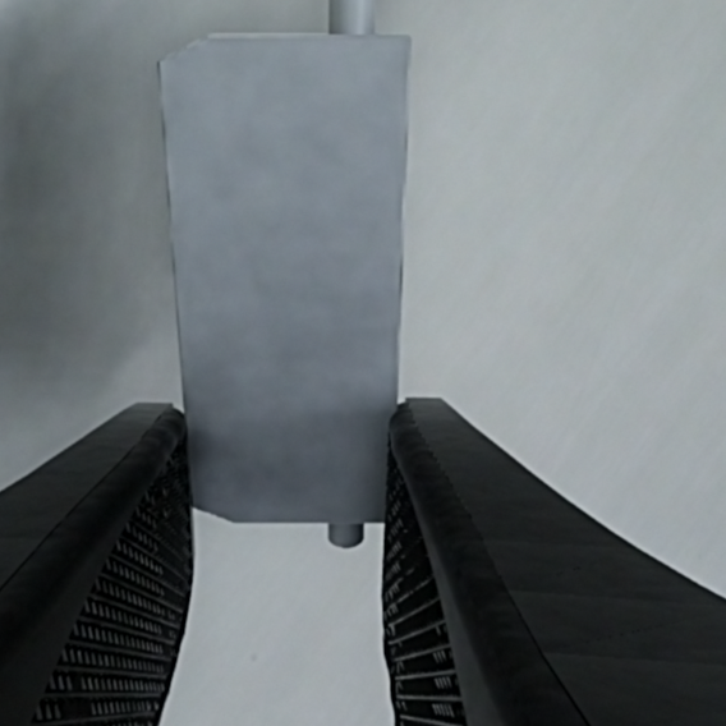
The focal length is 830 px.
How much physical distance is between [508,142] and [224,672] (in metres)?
0.109

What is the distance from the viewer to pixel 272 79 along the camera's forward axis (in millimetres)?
71

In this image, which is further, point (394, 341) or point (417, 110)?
point (417, 110)

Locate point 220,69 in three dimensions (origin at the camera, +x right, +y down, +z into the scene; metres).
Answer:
(-0.012, -0.025, 0.070)

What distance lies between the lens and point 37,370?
11.0 cm

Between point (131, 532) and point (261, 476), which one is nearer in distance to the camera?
point (131, 532)

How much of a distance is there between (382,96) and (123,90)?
0.047 meters

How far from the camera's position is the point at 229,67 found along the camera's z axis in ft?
0.230

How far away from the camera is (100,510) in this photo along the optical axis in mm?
60

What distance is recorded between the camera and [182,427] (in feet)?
0.267

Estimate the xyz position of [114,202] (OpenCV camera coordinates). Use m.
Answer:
(-0.033, -0.021, 0.109)

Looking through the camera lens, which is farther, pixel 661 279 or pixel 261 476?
pixel 661 279

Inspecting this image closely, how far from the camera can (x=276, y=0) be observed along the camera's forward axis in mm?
112

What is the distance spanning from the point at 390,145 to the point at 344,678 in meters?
0.134

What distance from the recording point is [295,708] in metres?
0.169

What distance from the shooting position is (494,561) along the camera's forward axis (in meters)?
0.051

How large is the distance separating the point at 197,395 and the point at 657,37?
4.93 inches
